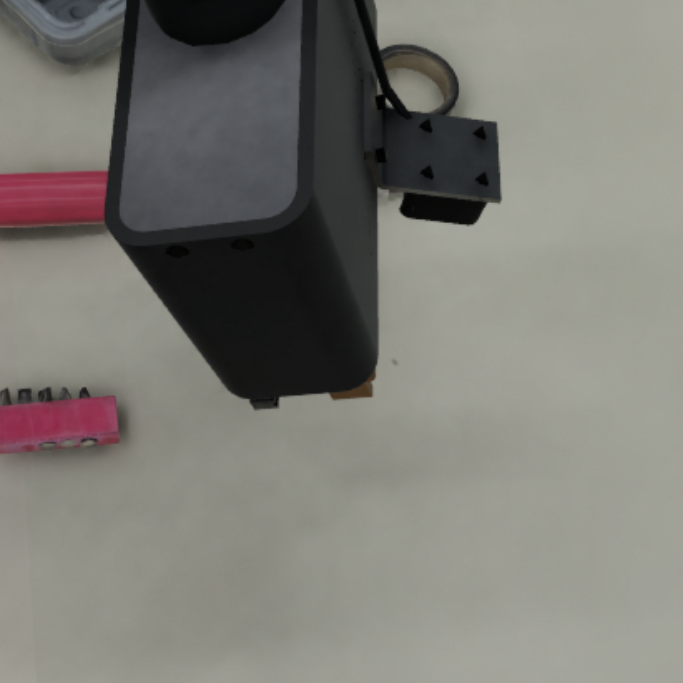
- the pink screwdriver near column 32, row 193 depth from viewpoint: 55 centimeters
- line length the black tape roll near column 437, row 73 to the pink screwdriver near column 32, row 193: 19 centimeters
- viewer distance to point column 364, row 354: 36 centimeters
